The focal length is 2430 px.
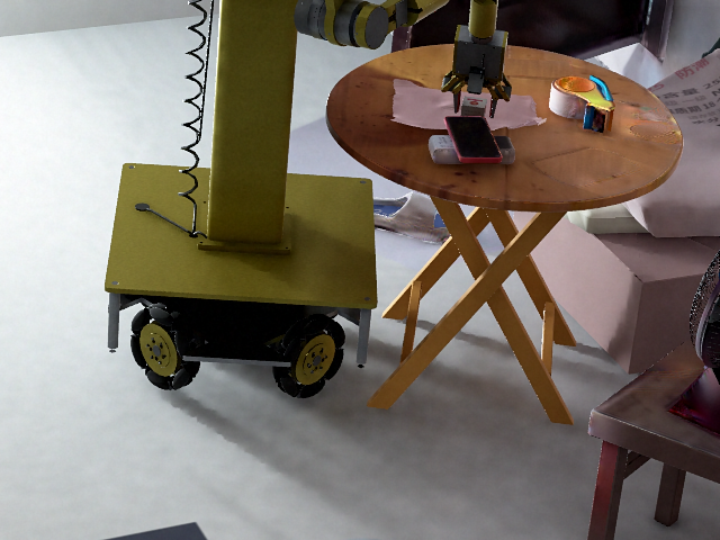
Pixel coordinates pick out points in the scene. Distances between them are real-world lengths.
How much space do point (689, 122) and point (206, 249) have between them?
108.2 cm

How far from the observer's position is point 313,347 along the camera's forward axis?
4.591 metres

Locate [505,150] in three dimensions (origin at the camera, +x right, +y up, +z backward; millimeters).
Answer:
(261, 215, -4353)

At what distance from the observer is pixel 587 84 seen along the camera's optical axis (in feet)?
15.066

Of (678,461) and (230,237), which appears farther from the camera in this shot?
(230,237)

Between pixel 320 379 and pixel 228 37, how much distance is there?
71.9 cm

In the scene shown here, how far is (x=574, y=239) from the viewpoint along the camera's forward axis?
496.9cm

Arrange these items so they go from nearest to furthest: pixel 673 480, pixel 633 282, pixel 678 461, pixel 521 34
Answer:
pixel 678 461
pixel 673 480
pixel 633 282
pixel 521 34

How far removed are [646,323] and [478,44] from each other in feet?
2.549

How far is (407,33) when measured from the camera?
16.313 feet

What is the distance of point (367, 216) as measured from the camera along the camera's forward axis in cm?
473.2

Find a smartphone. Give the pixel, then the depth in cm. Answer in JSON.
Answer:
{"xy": [477, 143], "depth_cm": 434.0}

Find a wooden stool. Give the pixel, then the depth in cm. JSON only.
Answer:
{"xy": [681, 440], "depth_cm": 399.4}

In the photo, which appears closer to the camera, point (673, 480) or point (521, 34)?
point (673, 480)

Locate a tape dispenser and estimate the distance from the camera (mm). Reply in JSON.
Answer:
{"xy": [568, 91], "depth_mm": 4537}

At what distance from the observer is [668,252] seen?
4856 mm

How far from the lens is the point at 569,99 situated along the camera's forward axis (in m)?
4.534

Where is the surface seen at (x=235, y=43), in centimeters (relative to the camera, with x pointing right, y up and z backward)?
(-22.4, 40.8, -437.2)

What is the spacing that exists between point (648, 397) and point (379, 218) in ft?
4.239

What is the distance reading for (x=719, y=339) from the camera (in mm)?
3920
